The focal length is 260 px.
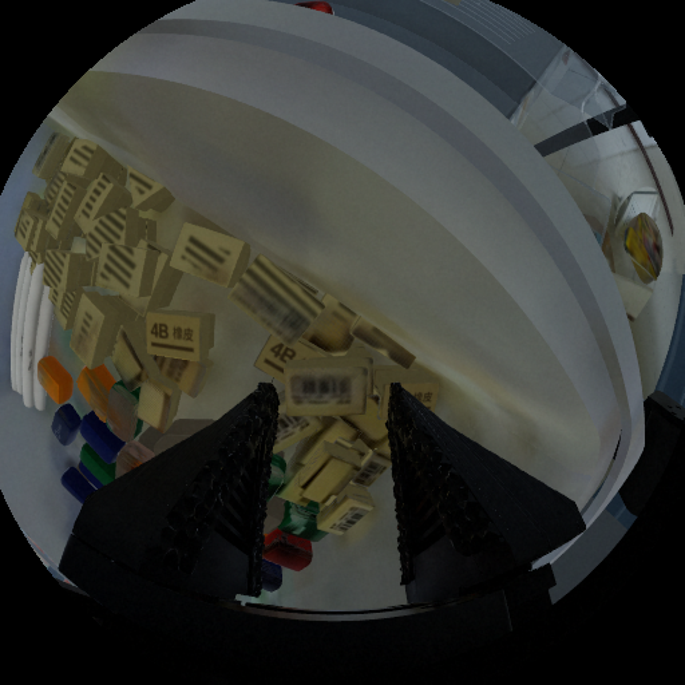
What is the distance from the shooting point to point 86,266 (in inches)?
3.53

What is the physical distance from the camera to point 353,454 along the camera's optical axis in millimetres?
117

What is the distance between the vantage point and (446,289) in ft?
0.10

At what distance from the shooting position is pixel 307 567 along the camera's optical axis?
117 mm

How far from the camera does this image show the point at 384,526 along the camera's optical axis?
10.0 cm

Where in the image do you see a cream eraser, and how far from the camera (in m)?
(319, 396), 0.096 m

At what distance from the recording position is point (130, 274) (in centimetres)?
8.1

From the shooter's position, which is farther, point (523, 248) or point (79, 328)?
point (79, 328)

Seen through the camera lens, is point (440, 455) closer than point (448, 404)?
Yes

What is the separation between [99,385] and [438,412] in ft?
0.65

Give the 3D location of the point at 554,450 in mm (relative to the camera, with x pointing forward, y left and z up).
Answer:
(54, -64, -32)

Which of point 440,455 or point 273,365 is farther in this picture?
point 273,365

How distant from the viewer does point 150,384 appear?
108 mm

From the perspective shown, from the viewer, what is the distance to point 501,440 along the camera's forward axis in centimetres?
7.9

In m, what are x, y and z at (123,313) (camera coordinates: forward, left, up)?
(0.094, 0.108, 0.014)

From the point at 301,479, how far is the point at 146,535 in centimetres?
9.7

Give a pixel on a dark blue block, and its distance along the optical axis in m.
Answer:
(63, 422), 0.106 m

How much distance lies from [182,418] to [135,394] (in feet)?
0.11

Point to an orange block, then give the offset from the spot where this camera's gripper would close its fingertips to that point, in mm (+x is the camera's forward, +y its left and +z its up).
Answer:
[56, 379], offset (3, 205, -6)

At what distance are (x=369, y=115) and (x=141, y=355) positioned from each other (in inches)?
5.43
